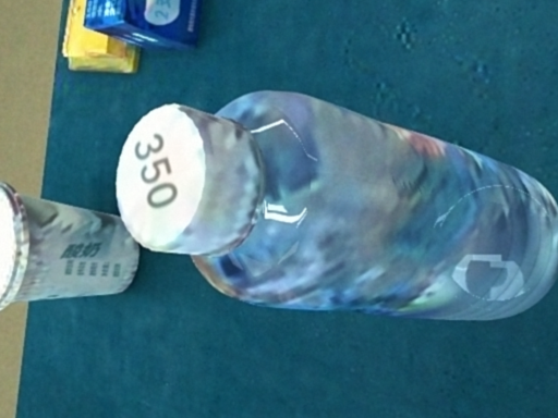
Q: If you measured from the camera, how much farther would pixel (136, 26) be than the clear water bottle near (472, 222)? A rough figure will do.
A: With the clear water bottle near (472, 222) set to zero depth, pixel (136, 26) sits at 19cm.
Q: Say the depth of pixel (176, 175). A rough figure will do.
A: In camera coordinates, pixel (176, 175) has a depth of 14cm.
Q: depth of pixel (237, 206)
A rough figure will do.
A: The depth at pixel (237, 206) is 14cm.
Q: For this image, determine the depth of pixel (170, 219). A rough figure will do.
A: The estimated depth of pixel (170, 219) from the camera is 14cm.
Q: What's the length of the vector from the clear water bottle near (472, 222) to pixel (176, 175)? A rough figure will do.
A: The real-world distance between the clear water bottle near (472, 222) and pixel (176, 175) is approximately 10cm.
Q: If I'm looking through this camera, how far away is pixel (191, 109)? A rough figure will do.
A: Measured from the camera, pixel (191, 109) is 15cm away.
Q: Camera-to-pixel (144, 155) range? A rough figure will do.
A: The distance from the camera to pixel (144, 155) comes out to 15cm.
Q: Say the depth of pixel (171, 207). A rough figure will do.
A: The picture puts pixel (171, 207) at a depth of 14cm.
